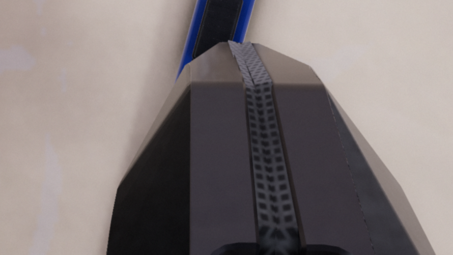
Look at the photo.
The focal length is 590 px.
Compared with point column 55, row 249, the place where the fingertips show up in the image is higher.
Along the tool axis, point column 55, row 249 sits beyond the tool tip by 0.2 inches.
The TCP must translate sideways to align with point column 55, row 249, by 1.7 inches to the left.
